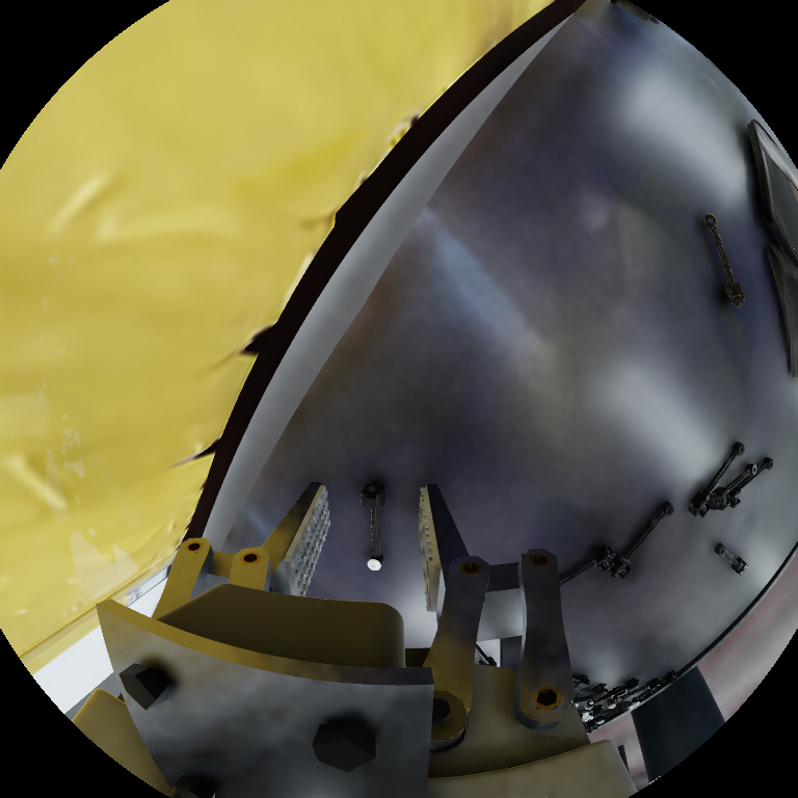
Question: The surface at column 498, row 358 sideways from the fingers: how far in millimeters? Number only. Positive means right.
Answer: +54

Question: Say the move that gets the fingers lined up with the surface at column 495, row 163. [millimeters] Number only. Positive means right and down.
Answer: (+57, -161)

Question: If the hand keeps moving straight where it points, how far until the fingertips are level with the surface at column 498, row 358 in millimeters? Number only.
Answer: 6

Question: The gripper must shift which way to line up with the surface at column 329, row 453, left or right?
Answer: left

